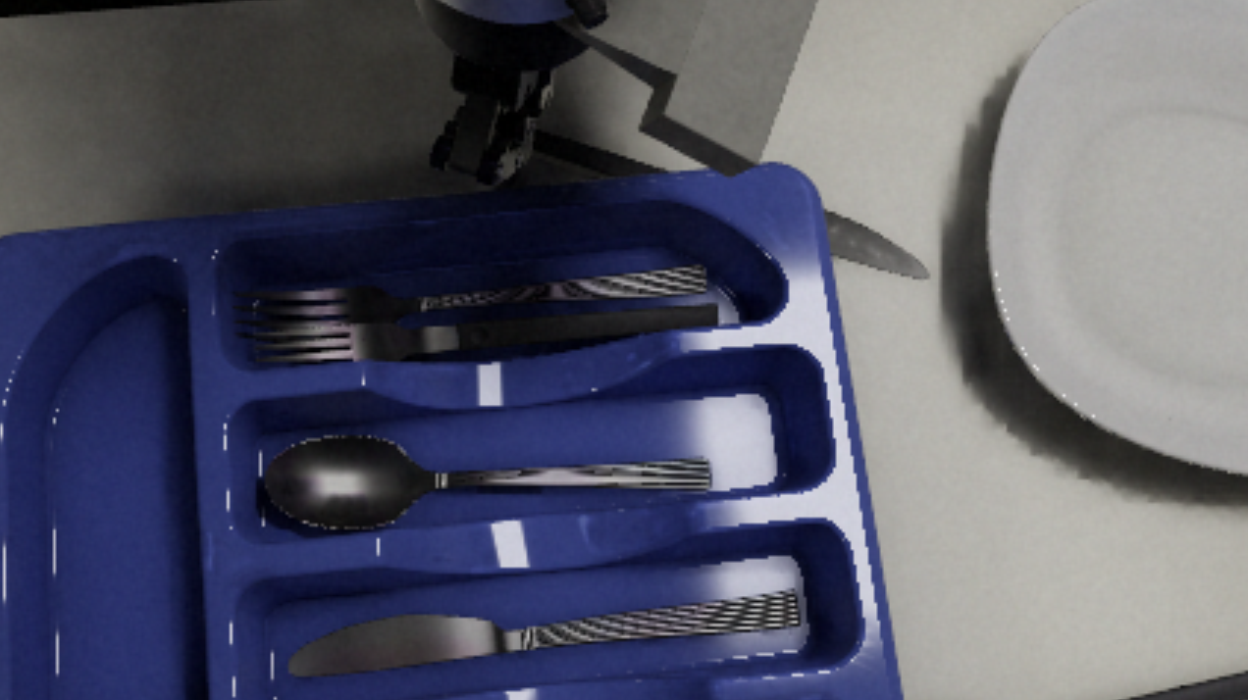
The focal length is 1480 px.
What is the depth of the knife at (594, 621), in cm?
60.0
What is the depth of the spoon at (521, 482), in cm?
60.9
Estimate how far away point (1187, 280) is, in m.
0.640
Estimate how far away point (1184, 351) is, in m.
0.632
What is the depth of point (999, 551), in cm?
61.5
